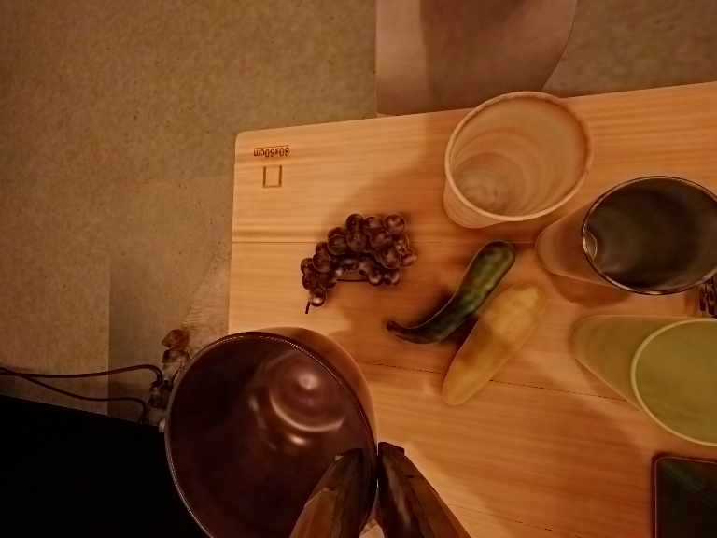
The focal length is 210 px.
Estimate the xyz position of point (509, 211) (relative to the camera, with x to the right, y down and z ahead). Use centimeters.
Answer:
(15.0, -5.7, 21.2)

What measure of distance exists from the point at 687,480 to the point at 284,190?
476 mm

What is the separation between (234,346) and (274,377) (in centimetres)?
6.3

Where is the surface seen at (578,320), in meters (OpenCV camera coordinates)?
(0.223, 0.053, 0.216)

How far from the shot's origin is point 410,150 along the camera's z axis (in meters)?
0.253

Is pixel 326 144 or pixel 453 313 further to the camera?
pixel 326 144

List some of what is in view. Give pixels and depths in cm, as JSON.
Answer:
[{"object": "dark green curved vegetable", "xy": [472, 291], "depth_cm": 21.0}, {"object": "dark grey container", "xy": [681, 250], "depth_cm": 15.3}, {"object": "dark purple grapes", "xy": [375, 231], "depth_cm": 22.4}, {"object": "cup", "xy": [490, 159], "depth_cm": 21.3}]

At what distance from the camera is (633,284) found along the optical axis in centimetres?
15.9

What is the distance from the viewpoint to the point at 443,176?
24.5 centimetres

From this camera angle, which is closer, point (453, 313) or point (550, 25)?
point (453, 313)

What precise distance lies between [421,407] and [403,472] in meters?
0.169

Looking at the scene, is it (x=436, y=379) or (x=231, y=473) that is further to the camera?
(x=436, y=379)

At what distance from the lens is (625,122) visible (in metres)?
0.210

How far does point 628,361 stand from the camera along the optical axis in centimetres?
14.6

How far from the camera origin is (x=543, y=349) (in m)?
0.221

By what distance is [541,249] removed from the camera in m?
0.208

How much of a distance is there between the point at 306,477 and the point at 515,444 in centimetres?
21.6

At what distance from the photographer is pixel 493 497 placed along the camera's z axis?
229mm
